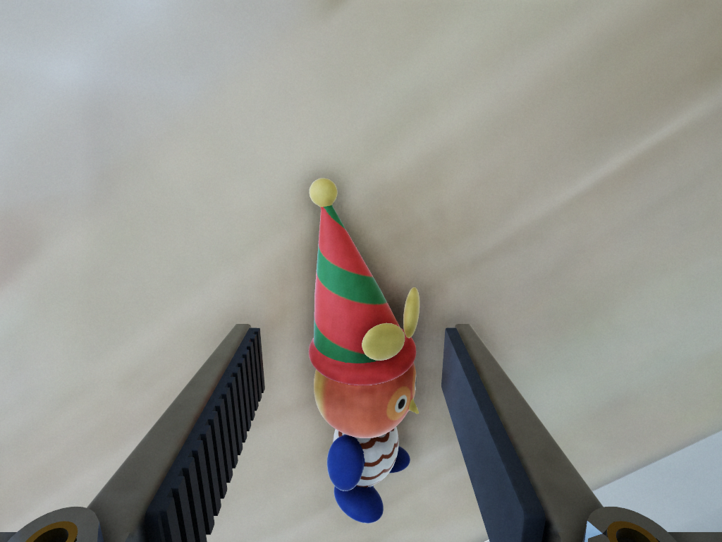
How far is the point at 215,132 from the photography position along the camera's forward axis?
12.0 cm

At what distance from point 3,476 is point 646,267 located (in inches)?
9.68

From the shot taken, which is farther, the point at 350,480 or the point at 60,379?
the point at 60,379

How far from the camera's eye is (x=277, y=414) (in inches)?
6.05

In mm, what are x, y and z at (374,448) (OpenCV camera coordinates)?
(4, 53, 127)

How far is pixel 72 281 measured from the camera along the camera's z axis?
0.447 ft

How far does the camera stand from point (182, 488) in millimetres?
68

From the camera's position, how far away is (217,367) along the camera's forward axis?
9.9cm

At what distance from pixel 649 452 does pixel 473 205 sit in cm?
12.0

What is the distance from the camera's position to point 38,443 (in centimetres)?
15.9

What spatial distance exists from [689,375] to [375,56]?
0.490ft

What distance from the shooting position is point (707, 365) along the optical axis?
0.146m

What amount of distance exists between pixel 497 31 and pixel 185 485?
125 millimetres

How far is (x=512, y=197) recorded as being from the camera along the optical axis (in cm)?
12.6

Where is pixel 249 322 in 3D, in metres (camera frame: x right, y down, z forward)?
(-0.037, 0.017, 0.141)

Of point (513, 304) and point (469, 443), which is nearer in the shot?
point (469, 443)

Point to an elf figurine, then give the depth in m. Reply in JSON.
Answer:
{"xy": [354, 387], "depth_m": 0.113}

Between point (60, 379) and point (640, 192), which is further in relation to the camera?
point (60, 379)
